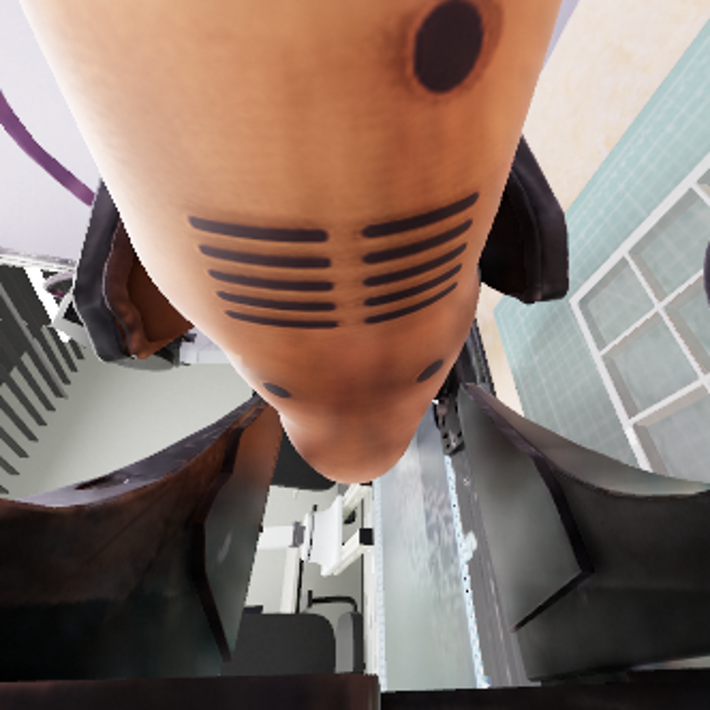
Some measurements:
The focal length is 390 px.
- Which is farther from the spot the photo was taken from, the power screwdriver seen at (264, 1) or the spot at (522, 148)?
= spot at (522, 148)
- Which is farther from the spot the photo was taken from, the spot at (336, 525) or the spot at (358, 426)?
= spot at (336, 525)
- Which is farther from the spot the photo was taken from, the spot at (550, 499) or the spot at (16, 187)?
= spot at (16, 187)
- Which is farther from the spot the photo was taken from, the spot at (291, 247) or the spot at (529, 398)?
= spot at (529, 398)
